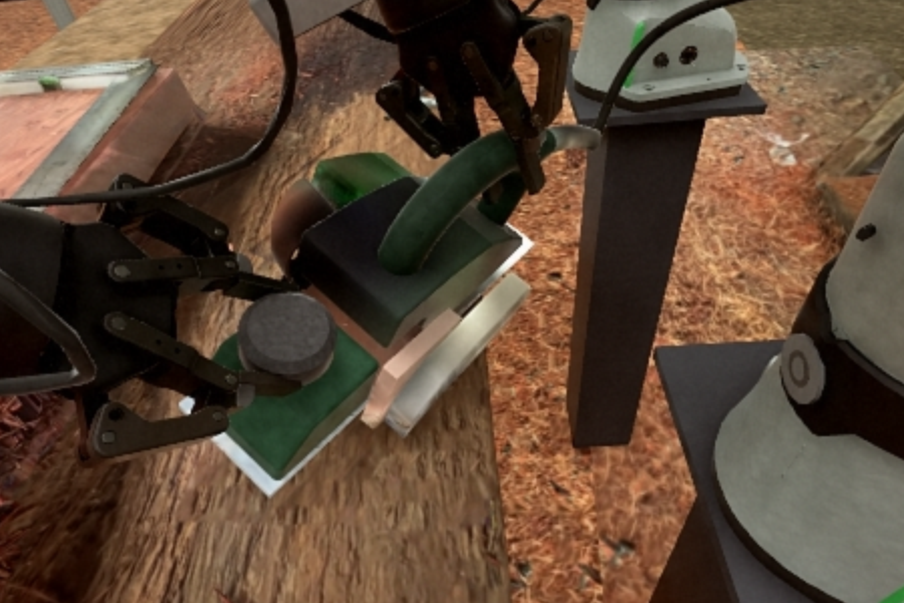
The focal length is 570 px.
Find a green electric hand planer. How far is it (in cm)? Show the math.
Pixel: (406, 336)
Edges: (222, 450), (508, 134)
Apparent span = √((508 − 222)² + (450 − 134)²) = 426 px
Actual span ≈ 27.5 cm
Depth = focal length × actual span / apparent span = 570 × 27.5 / 426 = 36.8 cm
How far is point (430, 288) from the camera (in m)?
0.361
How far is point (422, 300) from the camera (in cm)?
35.6
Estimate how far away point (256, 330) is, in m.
0.313
